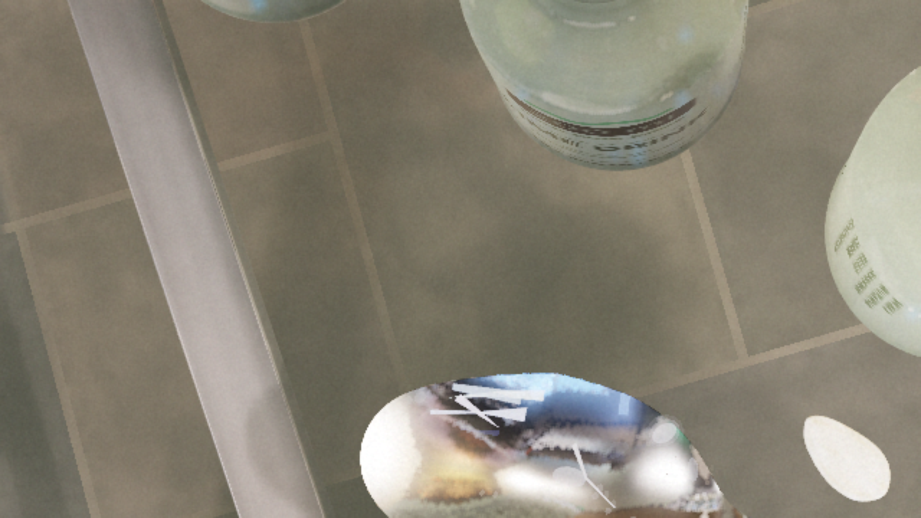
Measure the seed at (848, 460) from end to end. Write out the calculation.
Real span ~ 2.1 cm
Endpoints: (806, 418), (883, 495)
Apparent span = sqrt((883 - 806)**2 + (495 - 418)**2) = 109 px
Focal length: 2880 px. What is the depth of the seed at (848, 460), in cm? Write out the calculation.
Depth = focal length * real span / apparent span = 2880 * 2.1 / 109 = 55.5 cm
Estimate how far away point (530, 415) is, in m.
0.556
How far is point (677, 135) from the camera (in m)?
0.525
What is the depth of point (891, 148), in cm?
45.4
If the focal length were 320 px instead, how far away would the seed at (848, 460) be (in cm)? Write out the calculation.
Depth = focal length * real span / apparent span = 320 * 2.1 / 109 = 6.2 cm
